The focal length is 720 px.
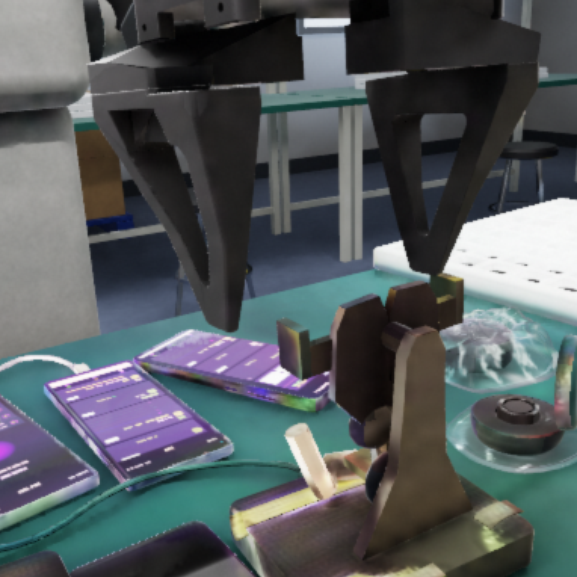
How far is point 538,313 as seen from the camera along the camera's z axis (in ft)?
2.097

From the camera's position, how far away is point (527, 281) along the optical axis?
2.165 ft

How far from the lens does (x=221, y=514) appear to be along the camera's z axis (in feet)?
1.250

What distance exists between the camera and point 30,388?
53.2 cm

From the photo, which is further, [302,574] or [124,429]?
[124,429]

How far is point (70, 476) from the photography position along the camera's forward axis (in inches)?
15.71

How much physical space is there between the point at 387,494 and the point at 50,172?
1.485 ft

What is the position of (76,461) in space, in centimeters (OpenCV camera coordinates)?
(-12.4, 10.1, 41.4)

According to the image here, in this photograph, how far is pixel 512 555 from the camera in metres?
0.327

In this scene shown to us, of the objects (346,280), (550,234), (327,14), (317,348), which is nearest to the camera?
(327,14)

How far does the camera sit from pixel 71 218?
656mm

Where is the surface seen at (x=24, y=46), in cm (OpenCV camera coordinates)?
(-20.9, -19.2, 57.0)

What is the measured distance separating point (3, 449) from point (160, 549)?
0.146m

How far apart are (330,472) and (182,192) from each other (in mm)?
184

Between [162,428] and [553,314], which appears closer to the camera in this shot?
[162,428]

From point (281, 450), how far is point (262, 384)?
72 millimetres

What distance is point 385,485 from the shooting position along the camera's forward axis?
31.4 centimetres
